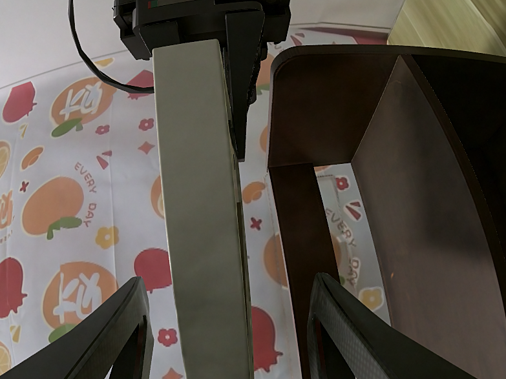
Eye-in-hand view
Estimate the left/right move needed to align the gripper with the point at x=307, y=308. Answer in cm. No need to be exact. right by 10
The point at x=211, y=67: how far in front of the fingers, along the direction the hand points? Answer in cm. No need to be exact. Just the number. 2
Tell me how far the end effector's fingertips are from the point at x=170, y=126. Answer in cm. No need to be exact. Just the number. 5
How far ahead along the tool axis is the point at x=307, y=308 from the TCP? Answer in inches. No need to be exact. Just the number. 6
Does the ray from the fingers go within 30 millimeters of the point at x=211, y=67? No
